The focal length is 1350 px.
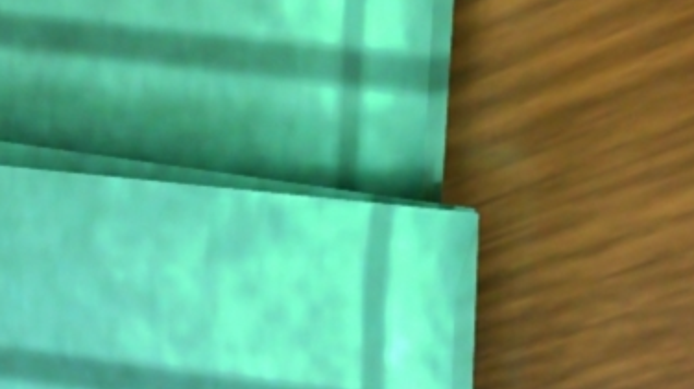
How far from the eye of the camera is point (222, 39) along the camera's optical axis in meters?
0.116

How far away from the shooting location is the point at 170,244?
11.3 cm

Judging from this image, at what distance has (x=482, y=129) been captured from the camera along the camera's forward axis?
0.116m

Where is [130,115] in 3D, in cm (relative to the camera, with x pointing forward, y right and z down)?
(12.0, -1.9, -0.7)

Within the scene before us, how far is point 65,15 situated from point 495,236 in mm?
43

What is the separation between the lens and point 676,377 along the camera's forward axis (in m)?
0.116

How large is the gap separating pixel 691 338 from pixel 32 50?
63 mm

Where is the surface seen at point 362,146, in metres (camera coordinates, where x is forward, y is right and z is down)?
(0.114, 0.001, -0.004)

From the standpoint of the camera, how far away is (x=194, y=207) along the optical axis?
0.113 m

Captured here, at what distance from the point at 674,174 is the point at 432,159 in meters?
0.020

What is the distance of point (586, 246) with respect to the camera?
0.116m

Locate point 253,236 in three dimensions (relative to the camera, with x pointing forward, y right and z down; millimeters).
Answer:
(111, -8, 3)

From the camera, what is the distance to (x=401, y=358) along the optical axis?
109 mm

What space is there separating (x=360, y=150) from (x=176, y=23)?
0.77 inches

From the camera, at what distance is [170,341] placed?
0.379 feet

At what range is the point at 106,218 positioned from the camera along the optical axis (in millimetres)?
115

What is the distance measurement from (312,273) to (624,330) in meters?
0.028

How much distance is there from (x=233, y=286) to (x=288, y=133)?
0.014 meters
